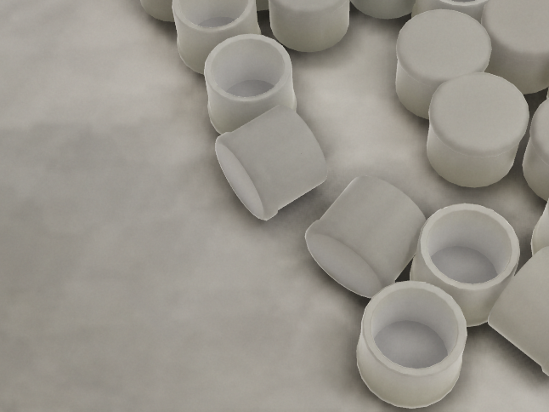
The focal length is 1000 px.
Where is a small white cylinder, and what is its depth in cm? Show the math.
Pixel: (421, 71)
Edge pixels: (396, 88), (476, 20)
Apparent size = sqrt((476 - 396)^2 + (88 - 20)^2) = 105 px
Actual size: about 2.4 cm
Depth = focal length * actual size / apparent size = 1000 * 2.4 / 105 = 22.9 cm
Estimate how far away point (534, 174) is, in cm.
21.3
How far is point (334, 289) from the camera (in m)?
0.210
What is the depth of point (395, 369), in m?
0.183
